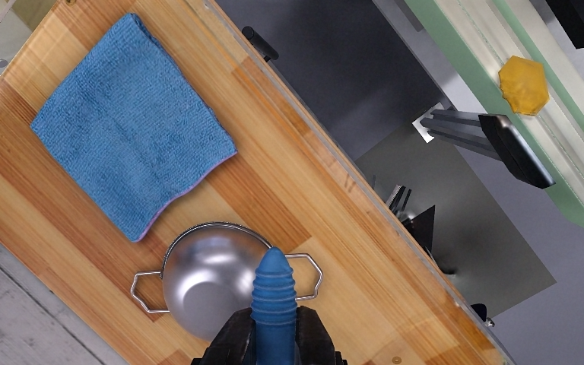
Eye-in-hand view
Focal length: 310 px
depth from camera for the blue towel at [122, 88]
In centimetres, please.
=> ~19.5 cm.
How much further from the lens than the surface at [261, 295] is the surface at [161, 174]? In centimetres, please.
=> ~6.2 cm.
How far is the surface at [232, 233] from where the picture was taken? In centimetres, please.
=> ~21.2 cm.
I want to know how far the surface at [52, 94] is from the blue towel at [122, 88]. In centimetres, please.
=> ~4.9 cm.
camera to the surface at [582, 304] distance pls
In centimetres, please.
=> ~74.2 cm.
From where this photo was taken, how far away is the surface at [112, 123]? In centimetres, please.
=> ~20.2 cm.
